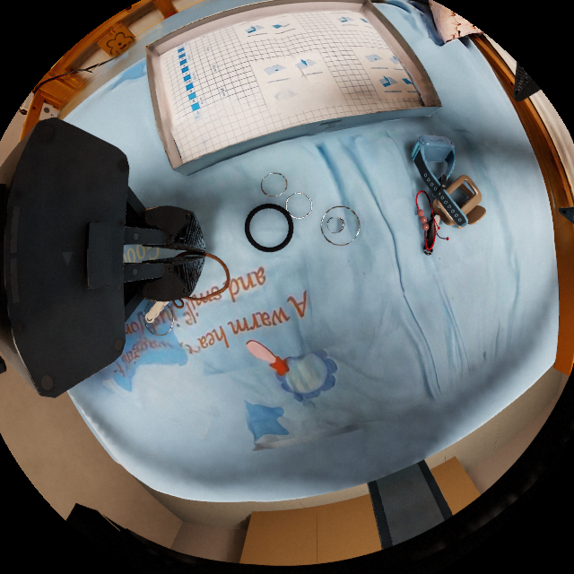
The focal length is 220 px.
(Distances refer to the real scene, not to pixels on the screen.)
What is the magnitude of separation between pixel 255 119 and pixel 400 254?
23.8 centimetres

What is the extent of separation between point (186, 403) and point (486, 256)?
0.44m

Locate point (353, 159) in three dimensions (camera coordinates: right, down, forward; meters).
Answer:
(0.076, -0.146, 0.216)

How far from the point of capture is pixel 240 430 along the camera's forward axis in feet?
0.83

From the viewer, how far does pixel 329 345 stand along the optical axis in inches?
9.43

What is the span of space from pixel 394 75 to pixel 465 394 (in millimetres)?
483

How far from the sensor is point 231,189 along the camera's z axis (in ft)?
0.78

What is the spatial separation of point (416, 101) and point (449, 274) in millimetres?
245

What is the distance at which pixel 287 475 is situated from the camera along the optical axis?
0.27 metres

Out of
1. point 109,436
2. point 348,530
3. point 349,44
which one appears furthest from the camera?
point 348,530

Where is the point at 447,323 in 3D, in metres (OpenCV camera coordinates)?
(0.202, 0.046, 0.226)

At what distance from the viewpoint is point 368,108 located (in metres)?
0.20

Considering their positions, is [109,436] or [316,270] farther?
[109,436]

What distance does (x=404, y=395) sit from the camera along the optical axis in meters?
0.23

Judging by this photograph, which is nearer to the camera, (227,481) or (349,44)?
(349,44)

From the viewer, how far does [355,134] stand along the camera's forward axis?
22.0 cm

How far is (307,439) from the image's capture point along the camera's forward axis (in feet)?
0.82

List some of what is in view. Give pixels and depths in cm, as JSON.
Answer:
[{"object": "shallow rectangular tray", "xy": [296, 87], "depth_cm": 19.5}, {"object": "brown hair tie", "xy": [226, 271], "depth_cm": 18.9}, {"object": "red beaded cord", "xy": [421, 215], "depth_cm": 21.7}, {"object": "black hair tie", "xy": [275, 249], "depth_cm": 24.5}]
